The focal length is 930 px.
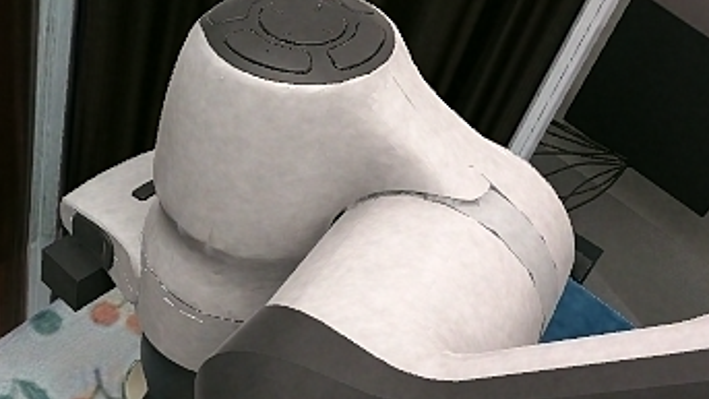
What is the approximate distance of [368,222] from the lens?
0.342 meters

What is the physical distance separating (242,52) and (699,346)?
0.600 ft

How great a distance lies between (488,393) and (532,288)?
0.303ft

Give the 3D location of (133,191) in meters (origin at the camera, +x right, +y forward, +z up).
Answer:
(-0.103, 0.463, 0.004)

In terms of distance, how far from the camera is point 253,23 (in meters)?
0.340

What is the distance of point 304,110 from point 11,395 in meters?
0.485

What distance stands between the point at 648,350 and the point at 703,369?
1.8 cm

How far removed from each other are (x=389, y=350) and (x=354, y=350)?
11 mm

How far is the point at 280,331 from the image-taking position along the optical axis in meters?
0.299

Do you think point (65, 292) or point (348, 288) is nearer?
point (348, 288)

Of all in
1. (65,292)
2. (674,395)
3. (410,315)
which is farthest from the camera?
(65,292)

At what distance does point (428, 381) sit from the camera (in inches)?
10.74

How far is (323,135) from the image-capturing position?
335 millimetres

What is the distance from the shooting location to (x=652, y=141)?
215.8 cm

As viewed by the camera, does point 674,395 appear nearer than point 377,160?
Yes

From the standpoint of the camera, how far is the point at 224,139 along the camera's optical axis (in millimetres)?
341

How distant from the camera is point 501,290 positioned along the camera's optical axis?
12.96 inches

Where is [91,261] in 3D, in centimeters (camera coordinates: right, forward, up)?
(-12.3, 46.9, -2.9)

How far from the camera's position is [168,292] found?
412 mm

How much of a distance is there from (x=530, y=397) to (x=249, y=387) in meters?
0.089

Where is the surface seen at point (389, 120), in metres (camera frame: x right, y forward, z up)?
(0.013, 0.337, 0.029)

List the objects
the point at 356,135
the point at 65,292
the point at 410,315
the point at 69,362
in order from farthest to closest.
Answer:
the point at 69,362 → the point at 65,292 → the point at 356,135 → the point at 410,315

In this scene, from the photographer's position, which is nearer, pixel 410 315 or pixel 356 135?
pixel 410 315
